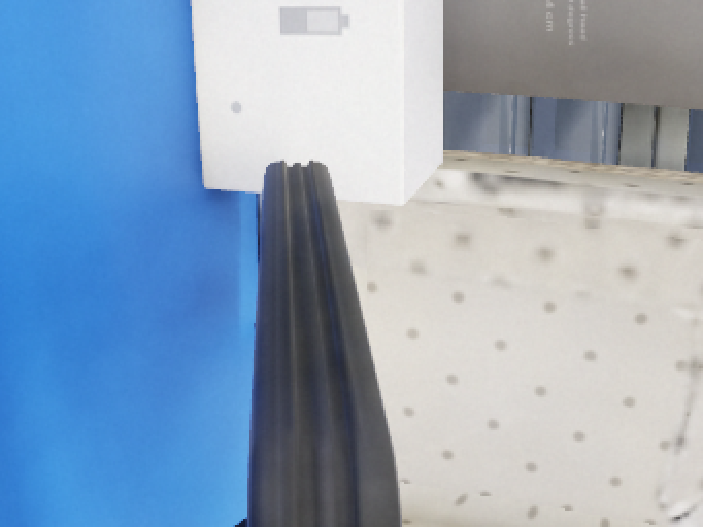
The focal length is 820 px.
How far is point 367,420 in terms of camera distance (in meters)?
0.127

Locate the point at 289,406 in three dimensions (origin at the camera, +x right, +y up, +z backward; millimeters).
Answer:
(-10, -23, -128)

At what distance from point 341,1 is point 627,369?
0.874 ft

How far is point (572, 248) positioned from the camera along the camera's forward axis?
1.421 feet

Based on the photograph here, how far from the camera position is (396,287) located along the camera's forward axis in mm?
472

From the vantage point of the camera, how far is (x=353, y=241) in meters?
0.469

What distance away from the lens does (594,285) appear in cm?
43.4

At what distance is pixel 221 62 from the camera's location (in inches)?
12.71

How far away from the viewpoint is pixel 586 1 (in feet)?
1.179

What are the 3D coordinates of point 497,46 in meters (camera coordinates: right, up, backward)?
(0.074, 0.108, -0.394)

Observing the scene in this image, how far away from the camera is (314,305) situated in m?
0.167

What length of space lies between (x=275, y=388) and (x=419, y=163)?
21.5cm

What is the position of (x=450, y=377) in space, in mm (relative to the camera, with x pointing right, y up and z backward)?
(59, -67, -476)

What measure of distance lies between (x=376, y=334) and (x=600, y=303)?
0.133m

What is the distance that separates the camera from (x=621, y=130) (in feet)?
1.394
